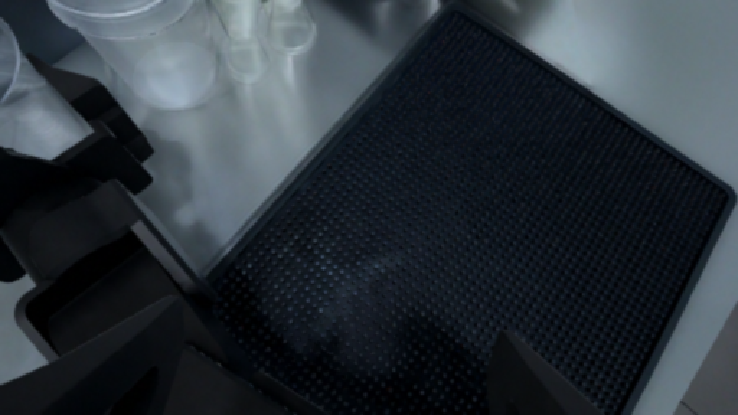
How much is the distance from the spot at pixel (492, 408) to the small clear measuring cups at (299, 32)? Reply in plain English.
The spot at pixel (492, 408) and the small clear measuring cups at (299, 32) are 36.9 centimeters apart.
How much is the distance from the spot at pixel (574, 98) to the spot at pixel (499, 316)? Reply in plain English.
The spot at pixel (574, 98) and the spot at pixel (499, 316) are 20.4 centimeters apart.
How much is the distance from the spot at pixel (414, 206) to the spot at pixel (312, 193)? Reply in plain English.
The spot at pixel (414, 206) and the spot at pixel (312, 193) are 8.2 centimeters apart.
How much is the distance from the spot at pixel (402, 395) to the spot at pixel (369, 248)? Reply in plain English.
The spot at pixel (402, 395) and the spot at pixel (369, 248) are 10.8 centimeters apart.
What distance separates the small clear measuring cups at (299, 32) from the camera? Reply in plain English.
The small clear measuring cups at (299, 32) appears at a camera distance of 41.1 centimeters.
